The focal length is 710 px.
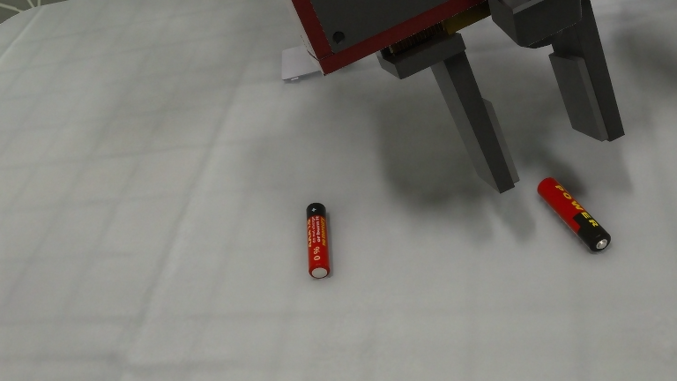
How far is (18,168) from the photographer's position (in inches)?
19.15

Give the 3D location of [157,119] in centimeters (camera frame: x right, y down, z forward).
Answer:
(-12.3, -4.8, 48.0)

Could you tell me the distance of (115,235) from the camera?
405mm

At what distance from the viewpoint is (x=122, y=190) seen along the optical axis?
435 mm

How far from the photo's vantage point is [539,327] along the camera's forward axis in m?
0.287

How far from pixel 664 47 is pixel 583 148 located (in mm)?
88

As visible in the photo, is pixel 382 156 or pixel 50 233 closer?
pixel 382 156

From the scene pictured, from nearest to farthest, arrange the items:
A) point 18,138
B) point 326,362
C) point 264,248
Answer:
point 326,362 → point 264,248 → point 18,138

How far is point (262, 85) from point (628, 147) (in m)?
0.237

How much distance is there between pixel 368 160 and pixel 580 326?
151 mm

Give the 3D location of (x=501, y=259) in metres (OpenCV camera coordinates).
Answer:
(0.073, 0.031, 0.317)

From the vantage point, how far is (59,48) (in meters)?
0.603

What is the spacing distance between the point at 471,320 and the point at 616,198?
9.0 cm

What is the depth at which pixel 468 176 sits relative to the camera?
1.176 feet

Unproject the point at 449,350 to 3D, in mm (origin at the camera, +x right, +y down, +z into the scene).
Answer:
(46, 66, 292)

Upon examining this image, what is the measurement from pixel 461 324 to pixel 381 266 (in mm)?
52

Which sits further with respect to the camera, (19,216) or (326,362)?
(19,216)

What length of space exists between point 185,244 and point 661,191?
0.239 metres

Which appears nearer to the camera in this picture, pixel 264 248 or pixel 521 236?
pixel 521 236

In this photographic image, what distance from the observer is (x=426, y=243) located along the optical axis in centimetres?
33.5

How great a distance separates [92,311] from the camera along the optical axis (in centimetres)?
36.7

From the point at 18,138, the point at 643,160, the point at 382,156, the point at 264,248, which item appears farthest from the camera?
the point at 18,138

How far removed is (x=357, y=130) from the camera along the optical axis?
0.411 m
